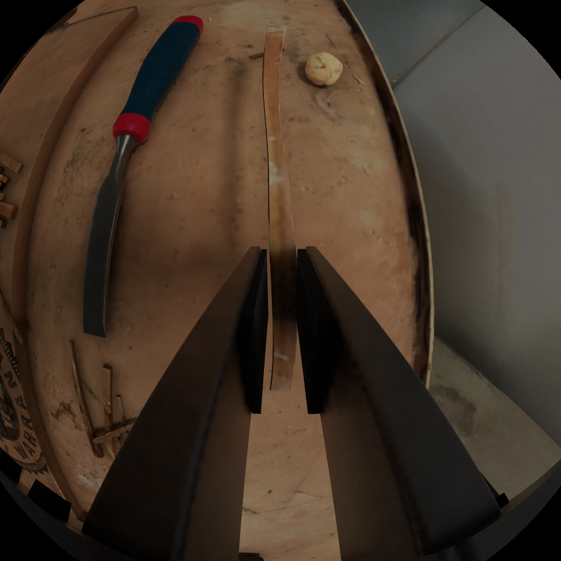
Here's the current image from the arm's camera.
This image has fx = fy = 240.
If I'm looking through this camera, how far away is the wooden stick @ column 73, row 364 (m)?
Its depth is about 0.12 m.
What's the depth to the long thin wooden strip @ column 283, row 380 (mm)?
Depth: 94 mm.
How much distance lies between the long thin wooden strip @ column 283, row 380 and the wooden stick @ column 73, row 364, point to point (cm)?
15 cm
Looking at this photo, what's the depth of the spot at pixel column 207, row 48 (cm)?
That's 14 cm.
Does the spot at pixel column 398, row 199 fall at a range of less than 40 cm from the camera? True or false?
True.
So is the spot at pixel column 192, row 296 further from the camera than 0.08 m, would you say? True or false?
True.
